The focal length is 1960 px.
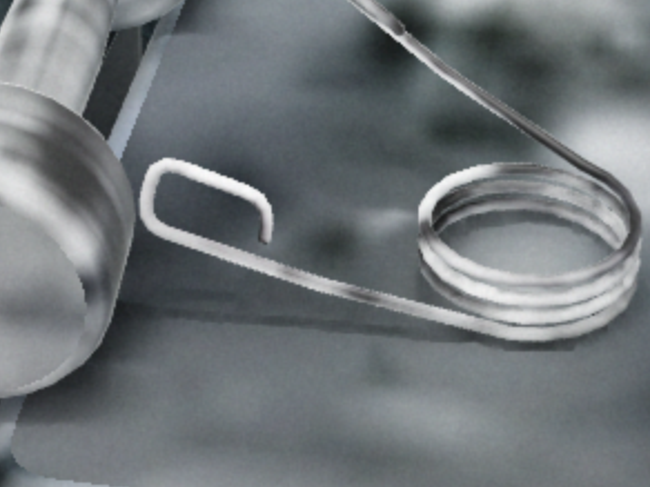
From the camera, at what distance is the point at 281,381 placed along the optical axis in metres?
0.521

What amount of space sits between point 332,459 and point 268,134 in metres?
0.148

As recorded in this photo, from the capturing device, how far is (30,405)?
51.6cm

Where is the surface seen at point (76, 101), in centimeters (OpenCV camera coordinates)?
(-7.1, -4.1, 55.9)

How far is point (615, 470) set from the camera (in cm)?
49.1

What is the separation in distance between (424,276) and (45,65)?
0.123m

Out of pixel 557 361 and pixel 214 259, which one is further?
pixel 214 259

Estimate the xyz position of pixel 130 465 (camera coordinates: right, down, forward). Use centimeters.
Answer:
(-4.9, 5.6, 49.7)

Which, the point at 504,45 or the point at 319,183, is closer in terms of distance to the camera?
the point at 319,183

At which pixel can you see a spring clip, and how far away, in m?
(624, 259), 0.525 m

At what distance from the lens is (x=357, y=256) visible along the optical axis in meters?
0.563

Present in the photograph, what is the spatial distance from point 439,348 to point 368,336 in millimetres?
20

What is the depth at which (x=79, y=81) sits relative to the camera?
0.563 meters

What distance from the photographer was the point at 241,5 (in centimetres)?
67.6

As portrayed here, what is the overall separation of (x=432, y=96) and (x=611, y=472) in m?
0.177

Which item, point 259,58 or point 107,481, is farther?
point 259,58

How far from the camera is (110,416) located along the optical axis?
51.1cm

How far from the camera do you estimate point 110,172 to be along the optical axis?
50.8 cm

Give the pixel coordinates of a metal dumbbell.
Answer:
(14, 176)
